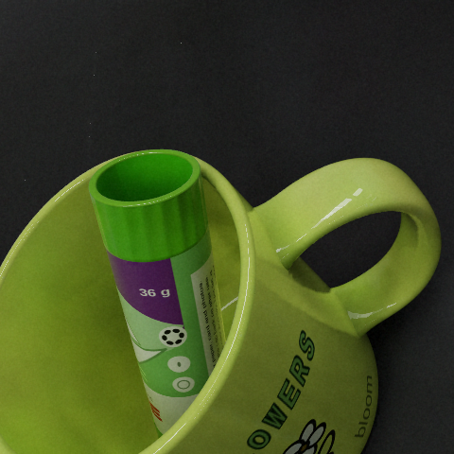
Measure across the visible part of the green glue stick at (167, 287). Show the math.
Real span ≈ 2.5 cm
Endpoints: (120, 301), (215, 274)
Span in the image = √((215 - 120)² + (301 - 274)²) = 99 px
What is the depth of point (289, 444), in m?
0.138
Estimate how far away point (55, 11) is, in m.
0.440
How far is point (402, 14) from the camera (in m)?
0.249
